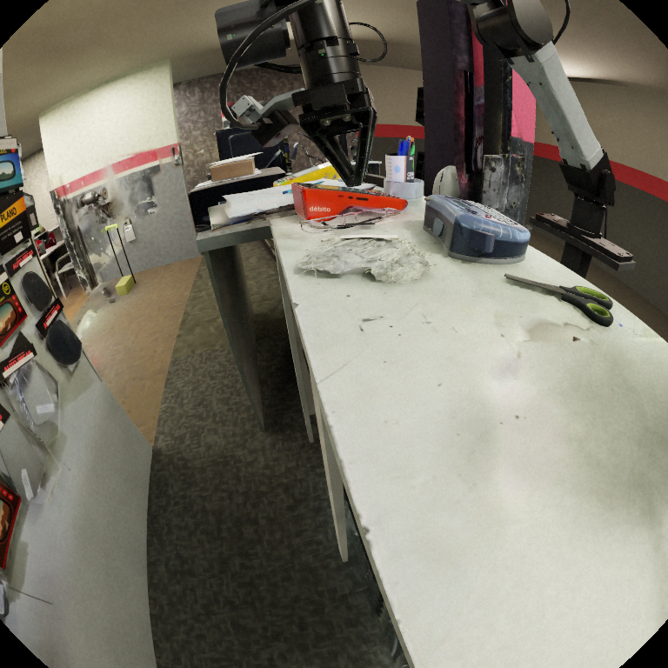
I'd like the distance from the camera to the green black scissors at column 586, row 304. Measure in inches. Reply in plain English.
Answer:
I'd say 9 in.
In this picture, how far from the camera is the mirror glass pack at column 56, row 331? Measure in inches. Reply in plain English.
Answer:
It's 31 in away.
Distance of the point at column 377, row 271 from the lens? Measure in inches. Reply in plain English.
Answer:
I'd estimate 11 in.
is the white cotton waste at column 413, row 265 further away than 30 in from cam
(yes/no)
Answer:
no
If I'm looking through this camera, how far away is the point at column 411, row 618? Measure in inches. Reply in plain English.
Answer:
3 in or so.
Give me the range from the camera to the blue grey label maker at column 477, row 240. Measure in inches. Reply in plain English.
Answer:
12 in, roughly.
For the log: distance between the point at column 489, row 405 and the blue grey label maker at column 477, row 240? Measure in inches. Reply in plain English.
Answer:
They're about 8 in apart.
